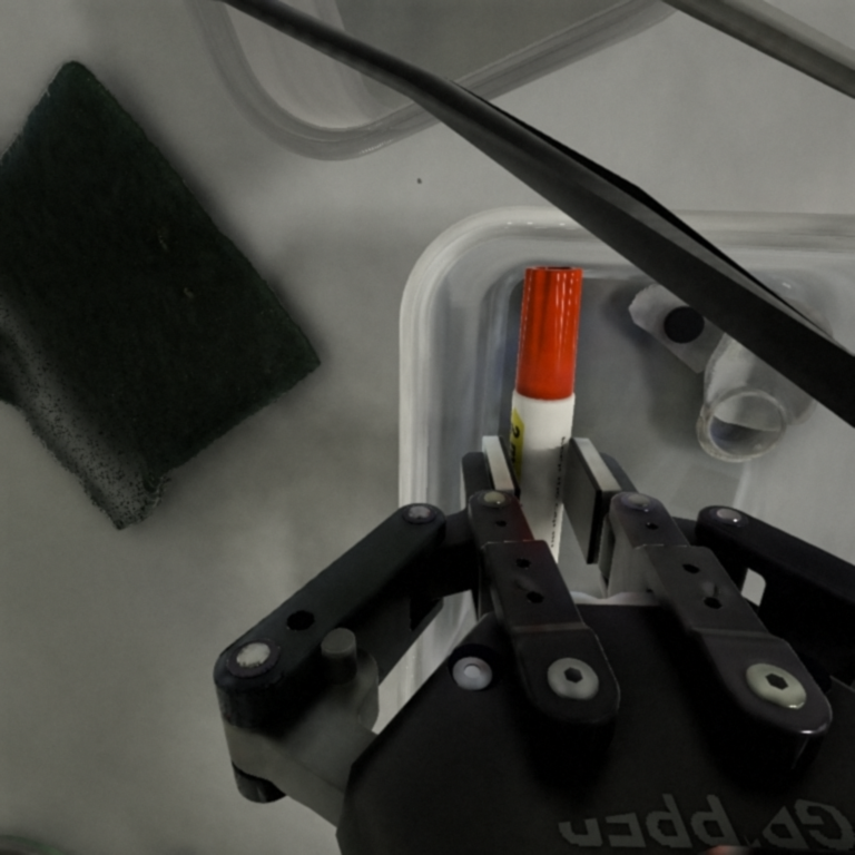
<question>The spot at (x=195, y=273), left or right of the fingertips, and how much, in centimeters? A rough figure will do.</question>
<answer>11 cm to the left</answer>
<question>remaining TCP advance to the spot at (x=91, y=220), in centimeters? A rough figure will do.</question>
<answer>4 cm</answer>
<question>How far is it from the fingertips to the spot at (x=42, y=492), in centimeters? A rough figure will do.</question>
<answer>24 cm</answer>
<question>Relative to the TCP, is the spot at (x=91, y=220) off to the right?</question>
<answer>no</answer>
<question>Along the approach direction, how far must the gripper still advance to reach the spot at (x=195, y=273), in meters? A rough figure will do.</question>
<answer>0.03 m</answer>
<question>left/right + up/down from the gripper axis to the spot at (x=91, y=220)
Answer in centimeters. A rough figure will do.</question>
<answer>15 cm to the left; 7 cm up</answer>
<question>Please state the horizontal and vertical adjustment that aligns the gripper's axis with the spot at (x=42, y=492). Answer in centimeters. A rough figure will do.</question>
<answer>22 cm to the left; 5 cm down</answer>
